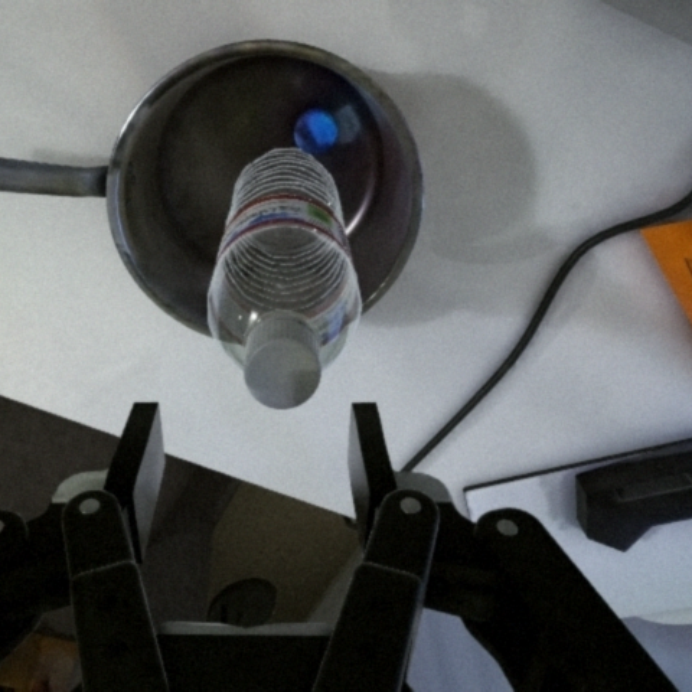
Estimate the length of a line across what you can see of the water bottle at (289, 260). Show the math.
Actual size ≈ 5.9 cm
Opposite edges: (216, 259), (353, 261)
Apparent size = sqrt((353 - 216)^2 + (261 - 259)^2) = 137 px
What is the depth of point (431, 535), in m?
0.12
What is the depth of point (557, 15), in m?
0.34
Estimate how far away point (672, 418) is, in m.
0.47
